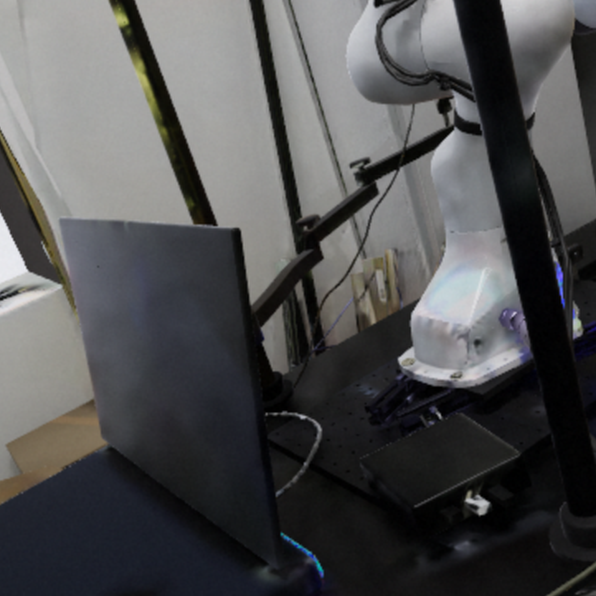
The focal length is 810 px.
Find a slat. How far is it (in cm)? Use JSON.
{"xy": [373, 309], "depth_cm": 208.7}
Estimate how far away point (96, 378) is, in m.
1.002
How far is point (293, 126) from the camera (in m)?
2.056
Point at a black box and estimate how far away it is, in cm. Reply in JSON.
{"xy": [474, 479], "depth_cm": 69.7}
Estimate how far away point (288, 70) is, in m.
2.021
